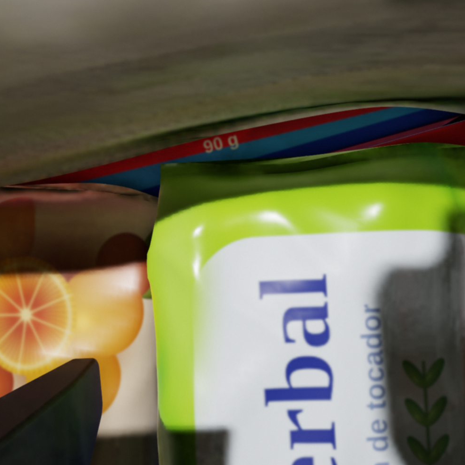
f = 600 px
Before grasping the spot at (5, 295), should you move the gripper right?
No.
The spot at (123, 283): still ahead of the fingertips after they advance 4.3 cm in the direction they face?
No.
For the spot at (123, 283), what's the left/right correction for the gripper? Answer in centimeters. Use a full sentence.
With respect to the gripper tips, the lateral displacement of the spot at (123, 283) is 3.9 cm to the left.
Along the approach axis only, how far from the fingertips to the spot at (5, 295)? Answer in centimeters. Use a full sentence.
Along where the gripper points, the separation between its tips and the spot at (5, 295) is 2.4 cm.
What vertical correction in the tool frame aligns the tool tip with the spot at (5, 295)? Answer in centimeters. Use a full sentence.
In the gripper's frame, the spot at (5, 295) sits relative to its pointing line, up or down, at 0.7 cm up.
